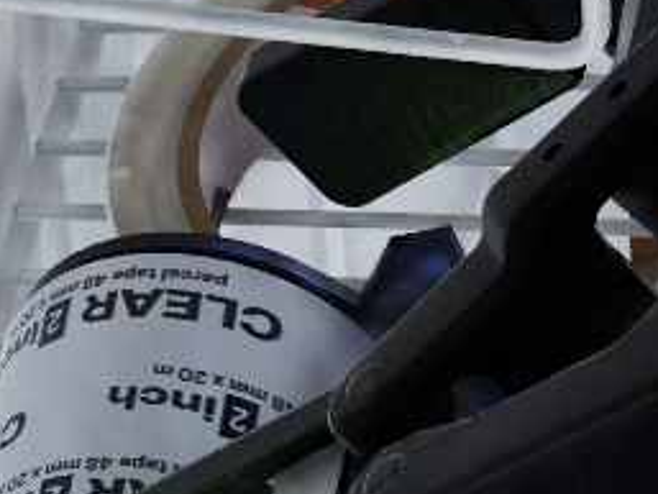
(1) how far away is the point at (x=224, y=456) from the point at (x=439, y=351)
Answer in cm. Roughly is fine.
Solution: 3 cm.
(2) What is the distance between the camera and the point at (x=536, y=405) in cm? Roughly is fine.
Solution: 58 cm.
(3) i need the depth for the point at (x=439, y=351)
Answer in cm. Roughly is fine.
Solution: 60 cm.
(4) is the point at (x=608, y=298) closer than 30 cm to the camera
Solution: No.
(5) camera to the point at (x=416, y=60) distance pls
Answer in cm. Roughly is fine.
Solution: 68 cm.
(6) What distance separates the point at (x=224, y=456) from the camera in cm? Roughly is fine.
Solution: 62 cm.
